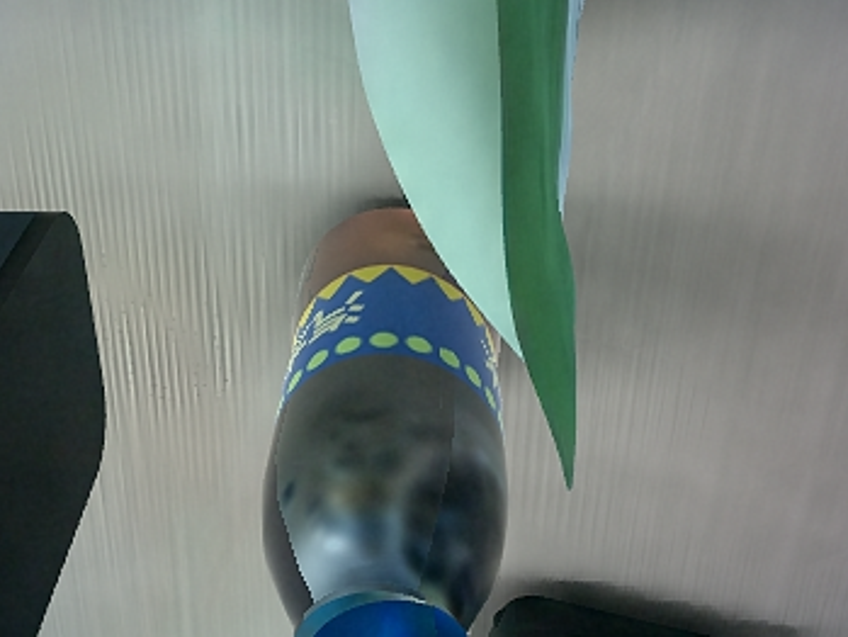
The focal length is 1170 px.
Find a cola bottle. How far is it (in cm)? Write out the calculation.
Location: (377, 356)
Edges: (275, 424), (502, 417)
Size in the image = √((502 - 275)² + (424 - 417)²) = 227 px
Real size ≈ 5.2 cm
Depth = focal length · real size / size in the image = 1170 · 5.2 / 227 = 26.8 cm
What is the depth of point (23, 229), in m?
0.078
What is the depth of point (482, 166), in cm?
14.2
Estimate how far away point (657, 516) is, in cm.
38.8
